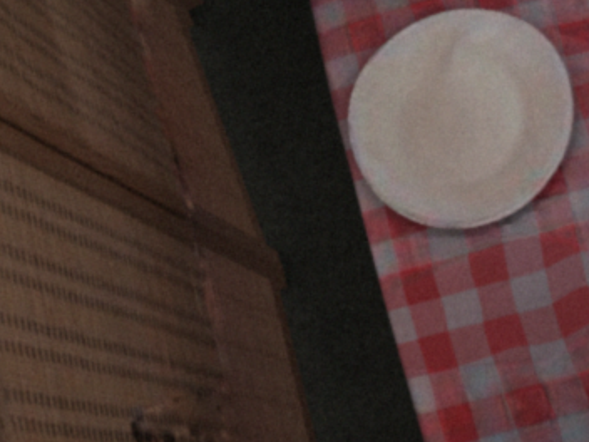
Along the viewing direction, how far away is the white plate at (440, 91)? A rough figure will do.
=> 112 centimetres from the camera.
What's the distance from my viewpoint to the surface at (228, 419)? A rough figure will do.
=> 147 centimetres or so.
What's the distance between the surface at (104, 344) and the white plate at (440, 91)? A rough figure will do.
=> Approximately 40 centimetres.
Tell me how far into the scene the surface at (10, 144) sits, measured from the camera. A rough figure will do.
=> Somewhere near 113 centimetres.
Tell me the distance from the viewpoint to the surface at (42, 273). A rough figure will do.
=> Somewhere near 112 centimetres.
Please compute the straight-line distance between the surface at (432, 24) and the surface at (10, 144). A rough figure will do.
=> approx 40 centimetres
